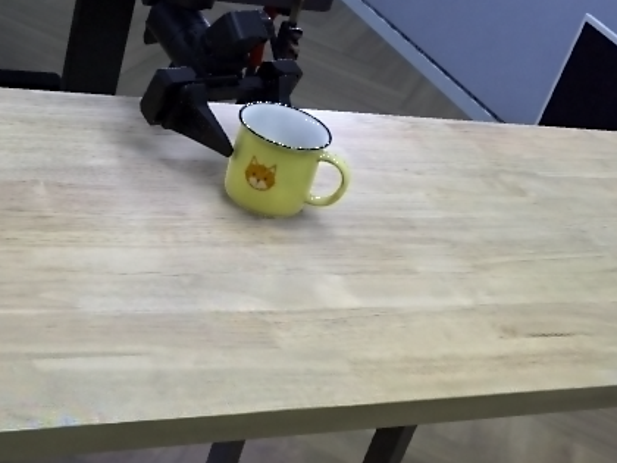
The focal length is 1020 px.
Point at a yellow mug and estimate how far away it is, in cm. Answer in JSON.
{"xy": [272, 152], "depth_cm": 97.9}
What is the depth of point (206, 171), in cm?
107.0
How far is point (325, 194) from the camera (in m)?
1.096
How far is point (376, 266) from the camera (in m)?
0.999
